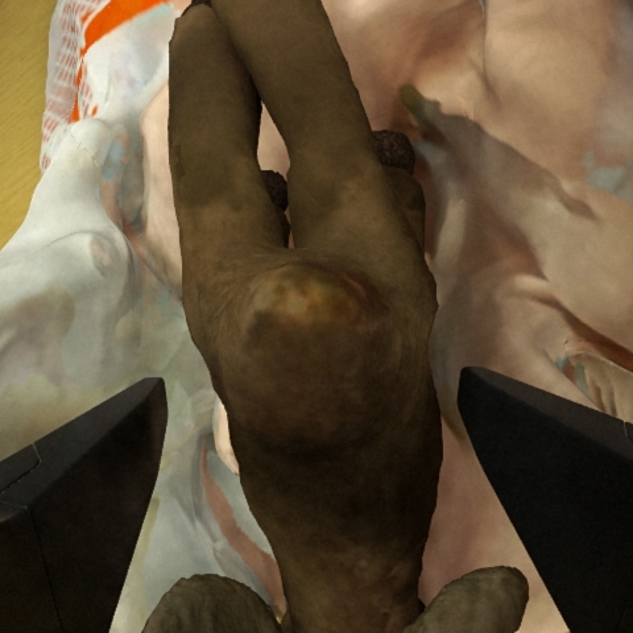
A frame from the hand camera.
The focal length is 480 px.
Q: Quick one: fingertip distance to the spot at column 186, row 132? Reply in plain English.
A: The gap is 6.4 cm.
